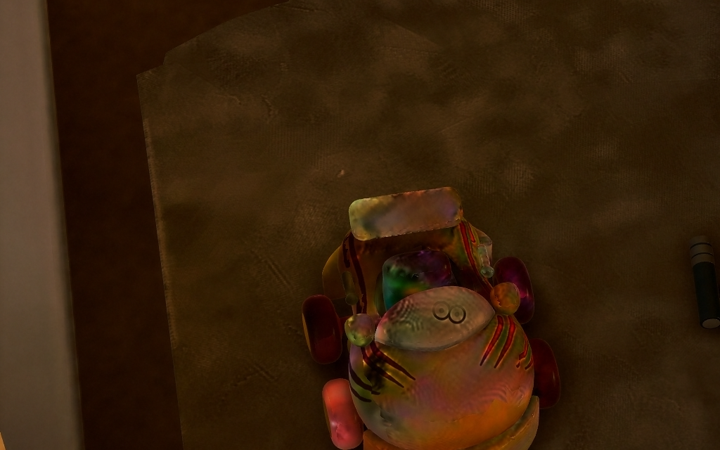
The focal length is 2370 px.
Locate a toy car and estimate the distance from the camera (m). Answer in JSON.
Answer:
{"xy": [443, 314], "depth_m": 0.968}

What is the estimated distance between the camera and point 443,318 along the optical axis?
0.968 metres

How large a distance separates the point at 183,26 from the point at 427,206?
91.1cm

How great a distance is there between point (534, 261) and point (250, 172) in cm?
14.0

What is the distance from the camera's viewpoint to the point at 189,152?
110.5 centimetres

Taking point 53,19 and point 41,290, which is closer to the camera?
point 41,290

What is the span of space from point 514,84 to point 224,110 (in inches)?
5.42

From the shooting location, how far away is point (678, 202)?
1.079 m

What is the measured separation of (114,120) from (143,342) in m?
0.205

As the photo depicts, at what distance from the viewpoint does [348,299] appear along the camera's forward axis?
3.286 ft

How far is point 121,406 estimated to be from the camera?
1.694 meters

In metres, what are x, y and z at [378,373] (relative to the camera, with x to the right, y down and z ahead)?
(0.008, 0.061, 0.972)

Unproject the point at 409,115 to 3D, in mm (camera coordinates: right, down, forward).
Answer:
(23, -51, 1113)

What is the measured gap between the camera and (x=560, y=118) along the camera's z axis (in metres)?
1.109

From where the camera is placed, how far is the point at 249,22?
114.8cm

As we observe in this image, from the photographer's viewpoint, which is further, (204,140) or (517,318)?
(204,140)

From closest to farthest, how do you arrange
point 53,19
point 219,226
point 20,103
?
point 219,226, point 20,103, point 53,19

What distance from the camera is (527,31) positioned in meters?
1.139
